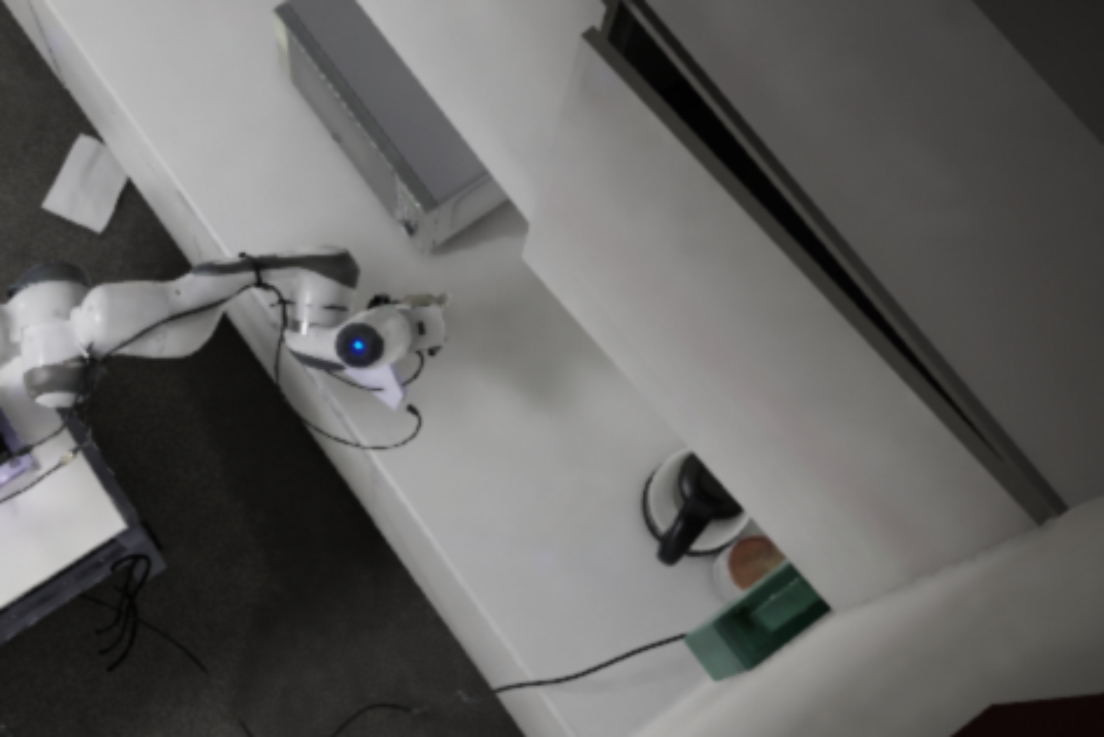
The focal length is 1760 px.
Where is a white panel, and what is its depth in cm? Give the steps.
Pixel: (801, 352)
Edges: (552, 145), (946, 565)
Apparent size = √((946 - 552)² + (565 - 145)²) = 576 px
Physical size ≈ 60.3 cm
Distance from the camera = focal length × physical size / apparent size = 1760 × 60.3 / 576 = 184.2 cm
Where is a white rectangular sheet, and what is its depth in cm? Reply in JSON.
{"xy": [90, 160], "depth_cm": 404.1}
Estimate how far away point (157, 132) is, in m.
3.112
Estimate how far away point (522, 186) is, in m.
2.304
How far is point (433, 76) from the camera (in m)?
2.366
